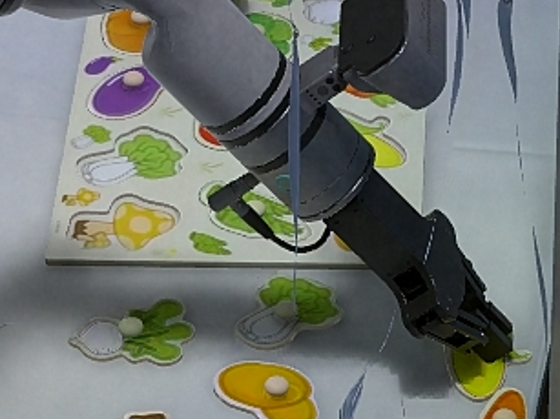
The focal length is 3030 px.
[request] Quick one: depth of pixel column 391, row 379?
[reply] The camera is 1.70 metres from pixel column 391, row 379.
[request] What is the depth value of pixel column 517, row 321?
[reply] The camera is 1.74 metres from pixel column 517, row 321.
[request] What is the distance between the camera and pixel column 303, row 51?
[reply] It's about 1.95 metres away.
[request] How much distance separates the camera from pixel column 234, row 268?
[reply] Maybe 1.79 metres.
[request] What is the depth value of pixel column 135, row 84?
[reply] 1.92 metres or so.
